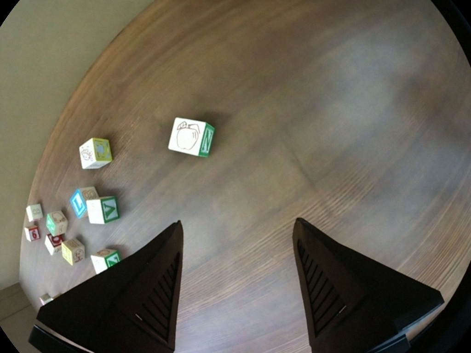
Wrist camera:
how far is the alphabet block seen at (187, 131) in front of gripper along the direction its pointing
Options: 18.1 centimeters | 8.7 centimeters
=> 8.7 centimeters
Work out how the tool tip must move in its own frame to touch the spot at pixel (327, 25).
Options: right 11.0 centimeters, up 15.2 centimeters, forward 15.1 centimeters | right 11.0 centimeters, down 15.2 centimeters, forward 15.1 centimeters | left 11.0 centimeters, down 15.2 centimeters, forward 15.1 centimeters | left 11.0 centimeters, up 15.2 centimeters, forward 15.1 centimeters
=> right 11.0 centimeters, up 15.2 centimeters, forward 15.1 centimeters
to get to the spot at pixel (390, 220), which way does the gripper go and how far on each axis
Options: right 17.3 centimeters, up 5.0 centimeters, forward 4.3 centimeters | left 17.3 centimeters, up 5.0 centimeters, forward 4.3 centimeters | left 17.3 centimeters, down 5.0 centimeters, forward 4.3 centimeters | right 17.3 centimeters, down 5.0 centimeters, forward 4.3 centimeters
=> right 17.3 centimeters, down 5.0 centimeters, forward 4.3 centimeters
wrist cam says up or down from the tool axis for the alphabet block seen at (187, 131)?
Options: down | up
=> up
